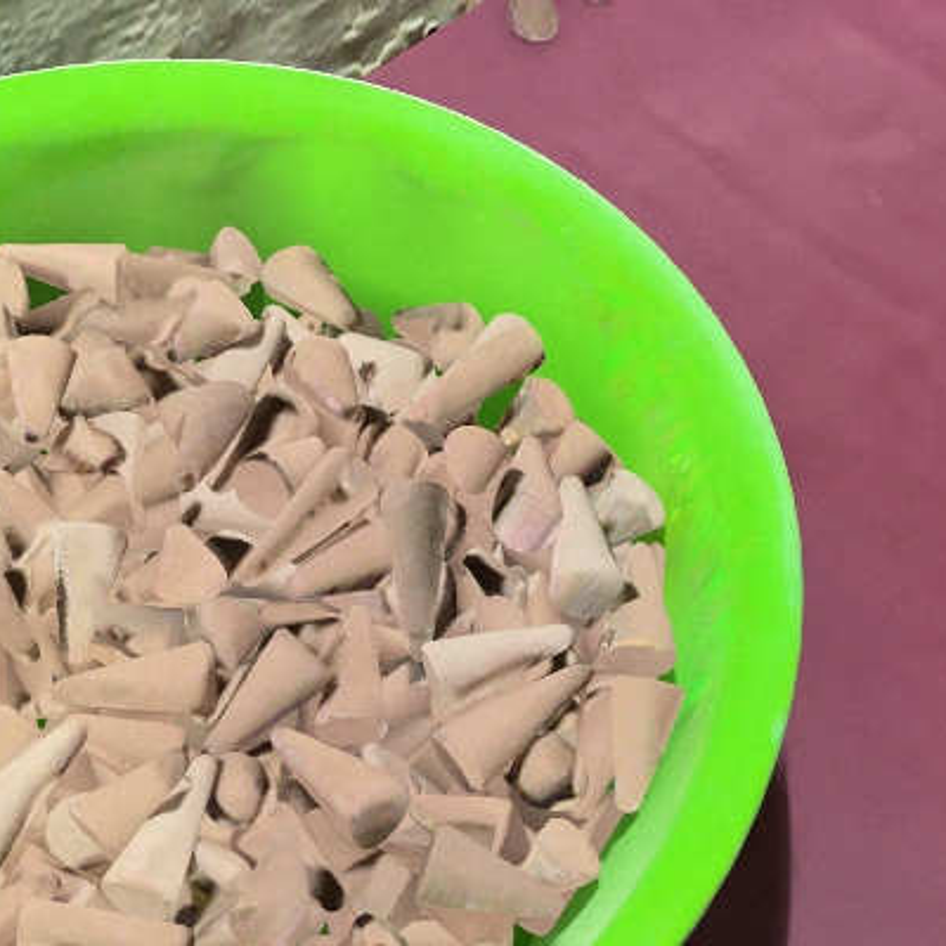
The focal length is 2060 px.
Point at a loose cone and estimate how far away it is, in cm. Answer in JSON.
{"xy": [417, 540], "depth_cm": 47.2}
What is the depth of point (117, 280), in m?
0.530
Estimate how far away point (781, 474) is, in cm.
46.1
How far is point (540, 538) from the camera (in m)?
0.479
